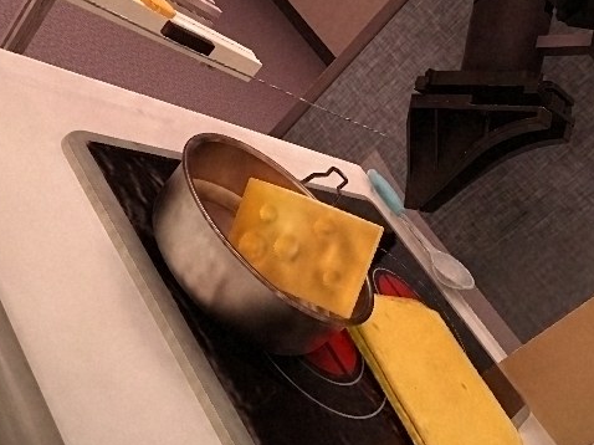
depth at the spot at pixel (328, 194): 39 cm.
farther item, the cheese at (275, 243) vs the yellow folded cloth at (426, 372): The yellow folded cloth.
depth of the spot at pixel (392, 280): 36 cm.
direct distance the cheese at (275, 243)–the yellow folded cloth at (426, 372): 12 cm.
